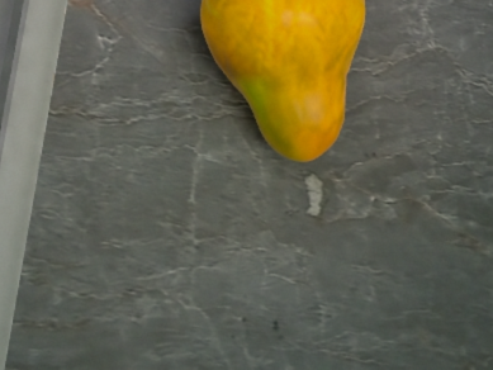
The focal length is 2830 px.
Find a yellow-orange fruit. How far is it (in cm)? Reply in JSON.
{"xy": [284, 62], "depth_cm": 111.8}
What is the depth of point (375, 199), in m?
1.157
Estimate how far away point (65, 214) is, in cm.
111.2
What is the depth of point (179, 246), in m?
1.122
